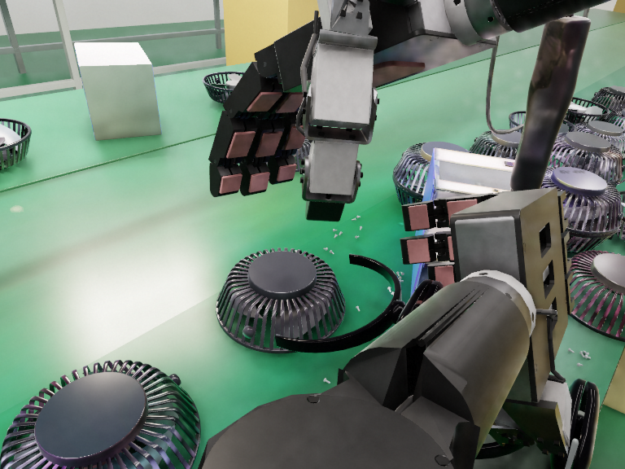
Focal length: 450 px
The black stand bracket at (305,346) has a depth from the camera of forty-two centimetres.
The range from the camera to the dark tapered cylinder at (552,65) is thirty-seven centimetres.
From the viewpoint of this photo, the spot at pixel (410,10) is twenty-six centimetres away.
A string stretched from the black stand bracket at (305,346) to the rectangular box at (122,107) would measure sixty-five centimetres.
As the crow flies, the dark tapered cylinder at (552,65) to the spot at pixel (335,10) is twenty-three centimetres.
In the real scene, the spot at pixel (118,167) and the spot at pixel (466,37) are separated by sixty-six centimetres, point to point.
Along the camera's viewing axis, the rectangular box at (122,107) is eighty-five centimetres out.
